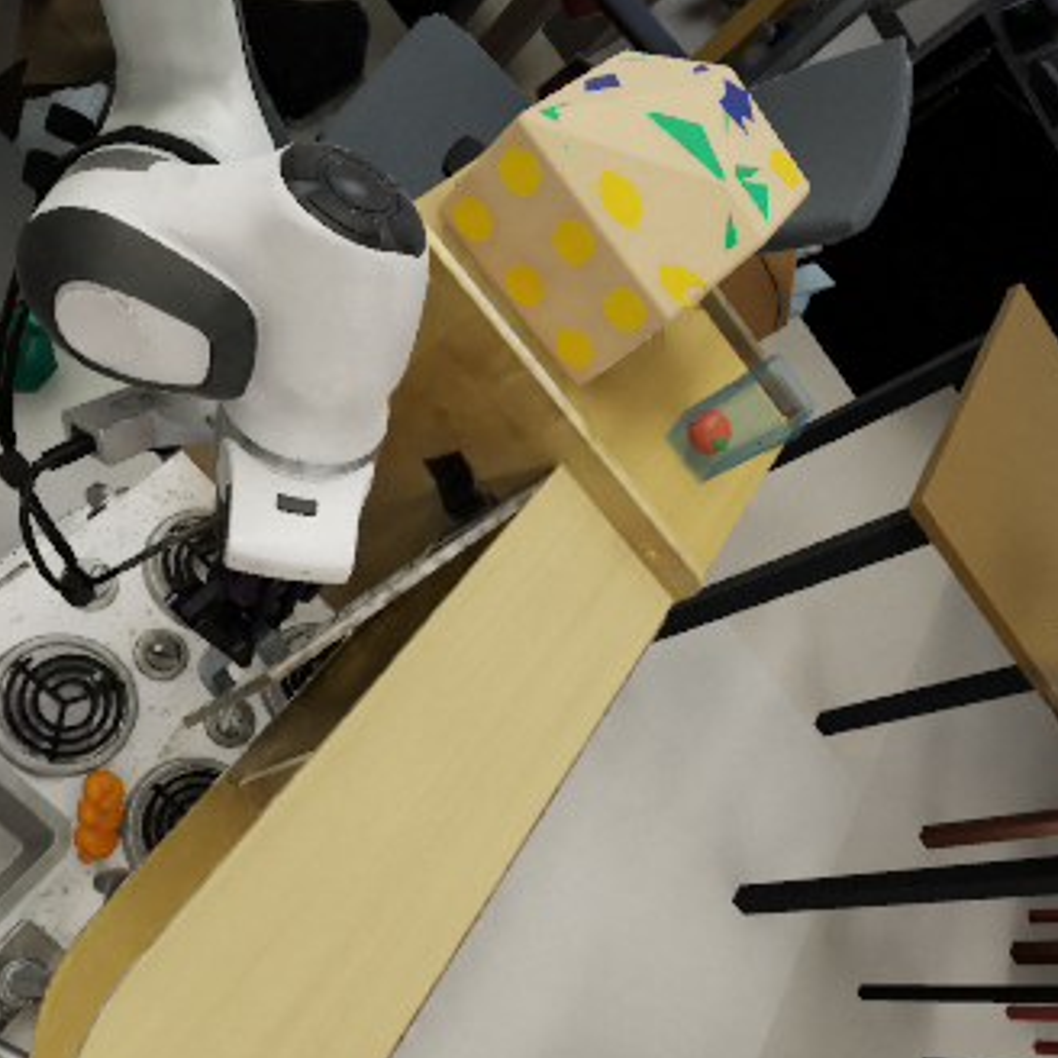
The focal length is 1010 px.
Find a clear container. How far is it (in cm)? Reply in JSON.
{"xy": [704, 443], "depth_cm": 87.1}
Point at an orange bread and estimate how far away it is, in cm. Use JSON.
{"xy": [101, 837], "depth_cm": 91.1}
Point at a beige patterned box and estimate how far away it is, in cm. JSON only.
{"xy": [614, 172], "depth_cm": 71.9}
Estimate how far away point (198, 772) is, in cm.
98.4
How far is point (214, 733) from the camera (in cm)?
101.8
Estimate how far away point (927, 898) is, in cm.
188.0
